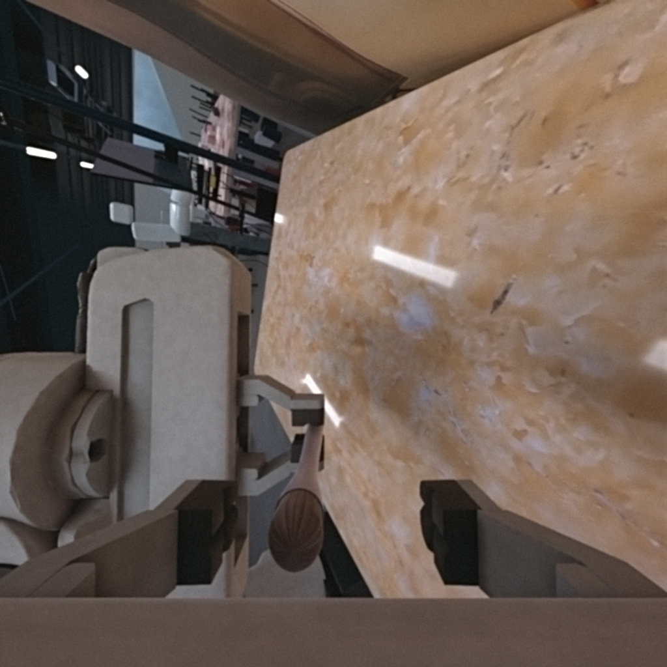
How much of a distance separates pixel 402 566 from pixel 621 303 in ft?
1.291

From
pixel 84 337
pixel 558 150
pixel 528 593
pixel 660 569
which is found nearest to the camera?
pixel 528 593

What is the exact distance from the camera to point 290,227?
692mm

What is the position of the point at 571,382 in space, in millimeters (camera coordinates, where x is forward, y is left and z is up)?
(211, -192, -40)

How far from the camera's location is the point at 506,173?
25.4cm

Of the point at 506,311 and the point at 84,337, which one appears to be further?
the point at 506,311

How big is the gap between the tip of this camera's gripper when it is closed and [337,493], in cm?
47.3

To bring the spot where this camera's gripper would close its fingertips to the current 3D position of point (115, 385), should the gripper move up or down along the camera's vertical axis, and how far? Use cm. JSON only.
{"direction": "up", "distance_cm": 2.6}

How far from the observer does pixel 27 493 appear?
0.107 m

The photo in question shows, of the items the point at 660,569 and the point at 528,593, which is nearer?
the point at 528,593

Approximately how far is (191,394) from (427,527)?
0.377 feet

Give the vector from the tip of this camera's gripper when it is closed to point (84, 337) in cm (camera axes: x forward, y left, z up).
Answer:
(6.1, 13.4, 5.0)

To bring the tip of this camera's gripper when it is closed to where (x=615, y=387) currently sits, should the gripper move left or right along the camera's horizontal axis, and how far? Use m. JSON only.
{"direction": "right", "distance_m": 0.207}

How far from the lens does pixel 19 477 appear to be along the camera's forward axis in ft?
0.342

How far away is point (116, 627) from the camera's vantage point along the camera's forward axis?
1.12 inches

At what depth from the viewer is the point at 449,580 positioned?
6.2cm

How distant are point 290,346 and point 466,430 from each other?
47.7 cm

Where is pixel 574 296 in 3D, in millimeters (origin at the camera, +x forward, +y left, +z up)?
(210, -194, 30)

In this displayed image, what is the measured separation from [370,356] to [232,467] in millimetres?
305

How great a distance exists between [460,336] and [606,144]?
18.4 centimetres

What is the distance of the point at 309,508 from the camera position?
68 millimetres

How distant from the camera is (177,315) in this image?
0.131 metres

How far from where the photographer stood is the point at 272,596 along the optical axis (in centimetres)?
45.4

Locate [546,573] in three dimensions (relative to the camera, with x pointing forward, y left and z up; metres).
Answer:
(0.051, -0.041, -0.047)

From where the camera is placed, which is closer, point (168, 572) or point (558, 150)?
point (168, 572)

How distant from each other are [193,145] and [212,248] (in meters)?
1.274

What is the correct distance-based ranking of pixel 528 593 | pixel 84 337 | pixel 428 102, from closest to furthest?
1. pixel 528 593
2. pixel 84 337
3. pixel 428 102
